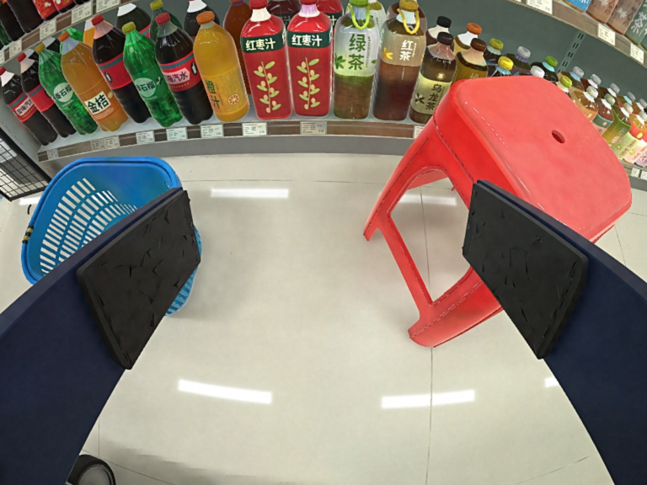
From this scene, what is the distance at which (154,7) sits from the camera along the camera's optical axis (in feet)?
1.562

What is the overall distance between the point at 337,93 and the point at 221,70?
10.10 inches

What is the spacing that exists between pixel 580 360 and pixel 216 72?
0.685 meters

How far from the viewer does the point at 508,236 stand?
0.066 m

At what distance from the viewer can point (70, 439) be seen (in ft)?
0.104

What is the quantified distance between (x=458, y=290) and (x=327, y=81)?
0.492 meters

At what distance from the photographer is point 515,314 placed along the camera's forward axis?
0.204 ft

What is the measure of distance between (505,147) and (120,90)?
815 millimetres

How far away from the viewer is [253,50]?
1.653 feet

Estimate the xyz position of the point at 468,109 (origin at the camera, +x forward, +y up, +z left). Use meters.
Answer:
(0.307, 0.156, -0.170)

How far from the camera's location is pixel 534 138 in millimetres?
292

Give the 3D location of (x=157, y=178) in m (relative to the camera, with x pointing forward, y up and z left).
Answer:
(0.556, 0.131, 0.341)

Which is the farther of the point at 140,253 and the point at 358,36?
the point at 358,36

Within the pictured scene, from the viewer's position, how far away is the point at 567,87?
1.698 feet

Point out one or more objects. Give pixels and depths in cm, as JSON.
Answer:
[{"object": "red plastic stool", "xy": [504, 125], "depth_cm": 29.6}, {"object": "blue plastic basket", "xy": [121, 177], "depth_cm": 56.5}, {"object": "green tea bottle", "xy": [362, 32], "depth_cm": 47.2}, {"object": "red juice bottle", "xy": [303, 61], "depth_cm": 54.2}, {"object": "large orange bottle", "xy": [221, 97], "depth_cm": 60.6}]

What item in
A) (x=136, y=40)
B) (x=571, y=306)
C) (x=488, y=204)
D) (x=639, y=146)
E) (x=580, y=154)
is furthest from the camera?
(x=639, y=146)

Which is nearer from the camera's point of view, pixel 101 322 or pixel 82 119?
pixel 101 322

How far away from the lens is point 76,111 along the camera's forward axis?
612 mm
